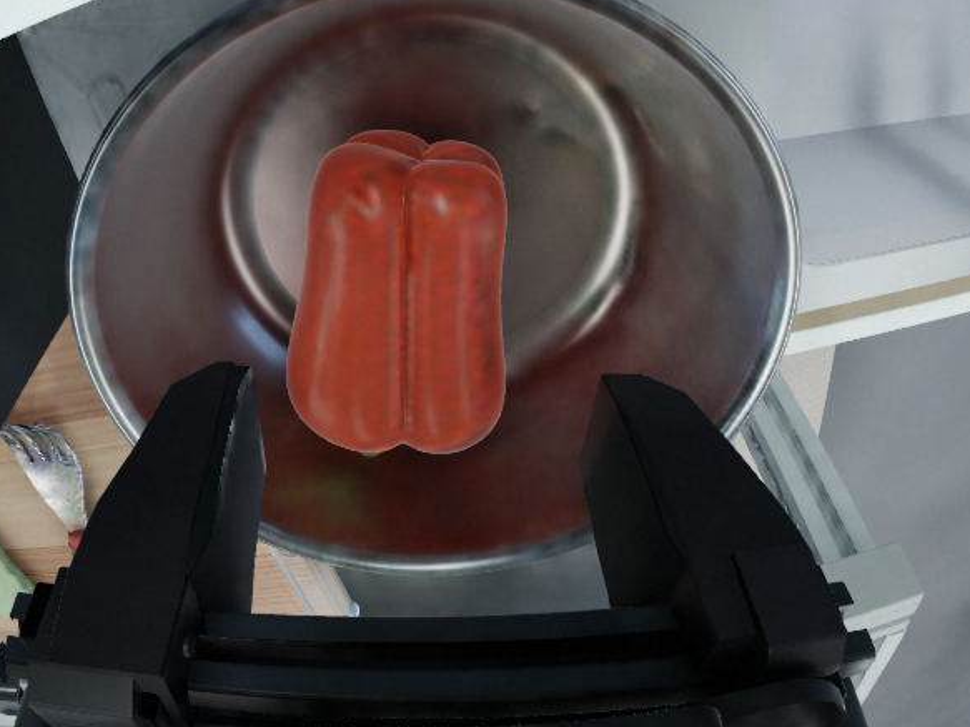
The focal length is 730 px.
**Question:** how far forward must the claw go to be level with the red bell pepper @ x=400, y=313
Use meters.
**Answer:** Approximately 0.021 m

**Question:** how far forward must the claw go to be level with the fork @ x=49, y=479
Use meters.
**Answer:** Approximately 0.076 m

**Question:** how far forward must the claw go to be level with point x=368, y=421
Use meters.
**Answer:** Approximately 0.015 m

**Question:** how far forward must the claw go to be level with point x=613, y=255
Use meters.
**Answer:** Approximately 0.055 m

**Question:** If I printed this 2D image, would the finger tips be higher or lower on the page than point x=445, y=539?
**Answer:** Higher

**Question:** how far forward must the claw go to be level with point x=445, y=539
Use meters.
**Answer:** Approximately 0.015 m

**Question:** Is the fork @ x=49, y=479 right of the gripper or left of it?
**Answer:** Left

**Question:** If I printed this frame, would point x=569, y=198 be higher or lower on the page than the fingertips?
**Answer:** Higher

